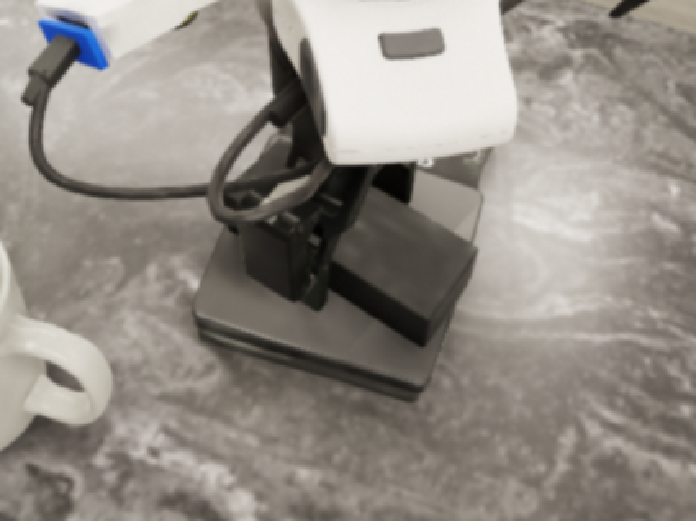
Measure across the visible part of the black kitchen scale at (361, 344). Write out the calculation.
True size ≈ 12.6 cm
Edge pixels: (201, 279), (436, 362)
Size in pixels = √((436 − 201)² + (362 − 279)²) = 249 px
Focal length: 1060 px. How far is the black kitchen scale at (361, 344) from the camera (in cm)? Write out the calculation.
Distance from the camera = focal length × true size / size in pixels = 1060 × 12.6 / 249 = 53.6 cm
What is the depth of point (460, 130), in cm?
34.0
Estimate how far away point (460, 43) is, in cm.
34.9
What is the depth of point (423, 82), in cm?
34.1
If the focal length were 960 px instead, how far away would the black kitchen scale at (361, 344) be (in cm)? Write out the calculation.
Distance from the camera = focal length × true size / size in pixels = 960 × 12.6 / 249 = 48.6 cm
